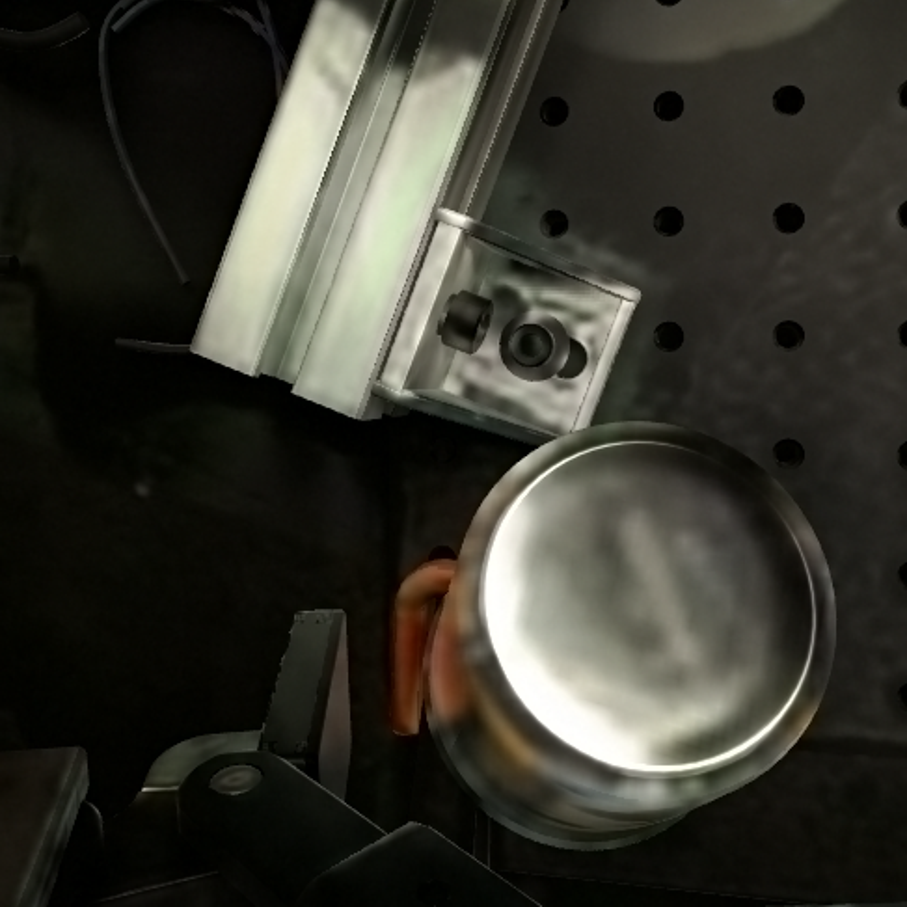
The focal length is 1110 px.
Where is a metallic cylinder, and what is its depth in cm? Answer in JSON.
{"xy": [621, 555], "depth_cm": 14.9}
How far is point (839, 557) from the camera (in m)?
0.24
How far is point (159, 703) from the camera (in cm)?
28.1
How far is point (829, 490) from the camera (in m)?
0.24
